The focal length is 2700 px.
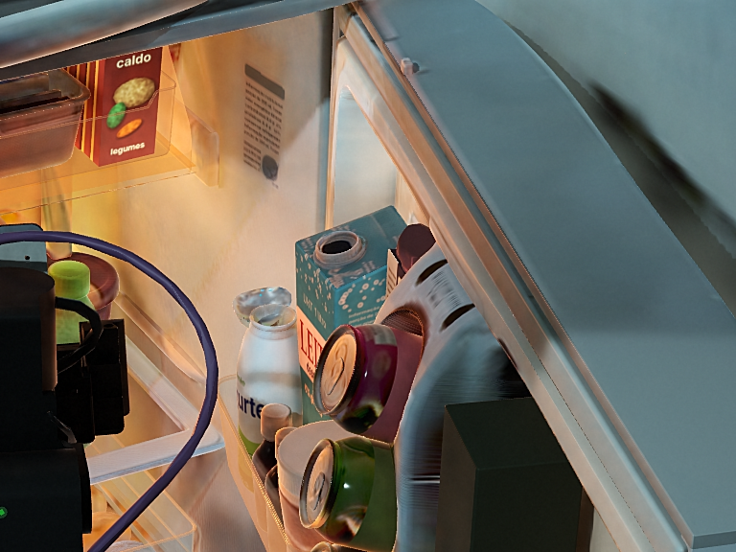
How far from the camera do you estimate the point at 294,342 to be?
183.0 cm

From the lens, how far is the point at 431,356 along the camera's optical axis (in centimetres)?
153.5

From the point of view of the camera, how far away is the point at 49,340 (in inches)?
57.52

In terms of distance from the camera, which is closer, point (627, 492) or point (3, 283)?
point (627, 492)

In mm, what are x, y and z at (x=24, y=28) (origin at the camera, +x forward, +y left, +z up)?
(1583, 202, 146)

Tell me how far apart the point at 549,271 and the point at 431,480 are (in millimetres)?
162

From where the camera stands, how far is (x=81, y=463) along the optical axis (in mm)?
1436

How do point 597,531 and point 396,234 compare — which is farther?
point 396,234

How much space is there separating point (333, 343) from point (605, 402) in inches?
10.57

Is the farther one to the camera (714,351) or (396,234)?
(396,234)

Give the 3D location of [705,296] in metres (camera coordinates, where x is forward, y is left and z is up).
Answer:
(1.455, -0.182, -0.011)

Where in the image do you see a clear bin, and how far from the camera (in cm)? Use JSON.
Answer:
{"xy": [112, 132], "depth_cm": 198.4}

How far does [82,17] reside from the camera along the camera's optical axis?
160.8cm

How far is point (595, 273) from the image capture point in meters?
1.472

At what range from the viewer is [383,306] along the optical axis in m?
1.607

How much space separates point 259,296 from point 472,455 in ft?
1.383

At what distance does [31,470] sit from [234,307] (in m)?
0.439

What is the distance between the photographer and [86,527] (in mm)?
1421
